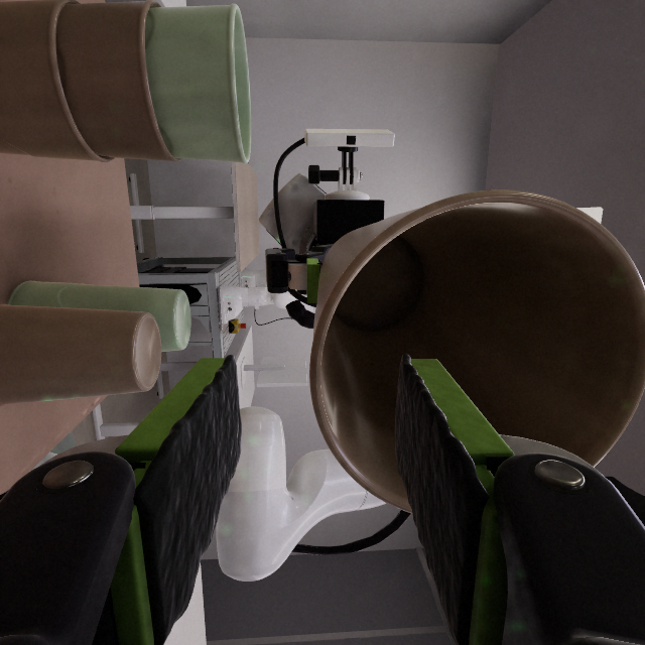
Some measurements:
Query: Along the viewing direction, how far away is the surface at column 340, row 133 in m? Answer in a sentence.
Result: The camera is separated from the surface at column 340, row 133 by 0.340 meters.
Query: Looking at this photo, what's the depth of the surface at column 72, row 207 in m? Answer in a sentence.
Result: The depth of the surface at column 72, row 207 is 0.530 meters.
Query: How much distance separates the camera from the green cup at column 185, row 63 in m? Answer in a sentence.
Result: Measured from the camera, the green cup at column 185, row 63 is 0.225 meters away.
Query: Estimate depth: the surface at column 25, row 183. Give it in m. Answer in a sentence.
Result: Measured from the camera, the surface at column 25, row 183 is 0.439 meters away.
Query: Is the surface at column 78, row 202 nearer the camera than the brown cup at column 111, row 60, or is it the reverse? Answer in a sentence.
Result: Comparing the surface at column 78, row 202 and the brown cup at column 111, row 60, the smaller distance from the camera belongs to the brown cup at column 111, row 60.
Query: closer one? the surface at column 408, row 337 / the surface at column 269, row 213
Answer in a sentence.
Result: For the surface at column 408, row 337 versus the surface at column 269, row 213, closer to the camera is the surface at column 408, row 337.
